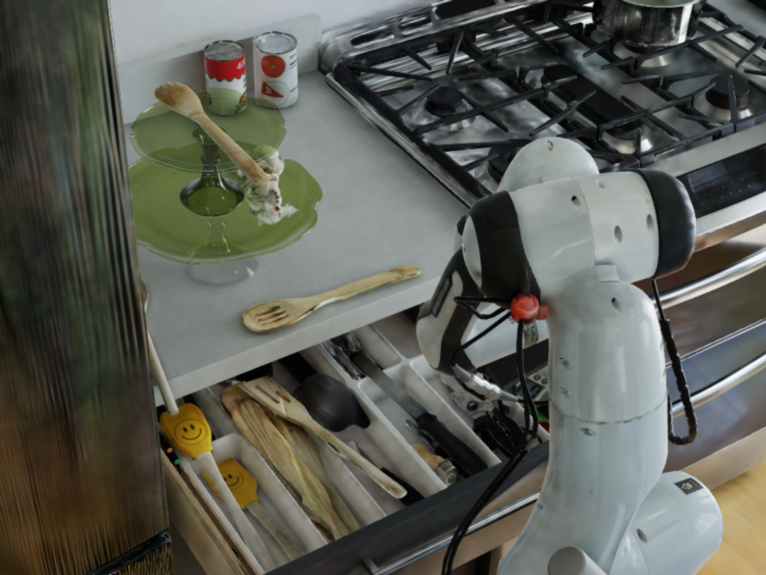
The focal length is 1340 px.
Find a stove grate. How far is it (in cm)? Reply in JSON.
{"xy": [535, 97], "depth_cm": 238.4}
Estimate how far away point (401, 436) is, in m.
1.922
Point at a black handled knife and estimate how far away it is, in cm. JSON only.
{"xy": [457, 454], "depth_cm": 191.0}
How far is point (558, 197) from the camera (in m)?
1.220
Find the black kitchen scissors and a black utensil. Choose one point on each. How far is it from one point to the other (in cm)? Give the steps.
Black kitchen scissors: at (512, 426), depth ≈ 195.5 cm
Black utensil: at (333, 398), depth ≈ 196.1 cm
Offset in the image plane ≈ 26.4 cm
Depth offset = 196.1 - 195.5 = 0.6 cm
Distance = √(offset in the image plane² + depth offset²) = √(26.4² + 0.6²) = 26.4 cm
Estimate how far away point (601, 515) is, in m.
1.246
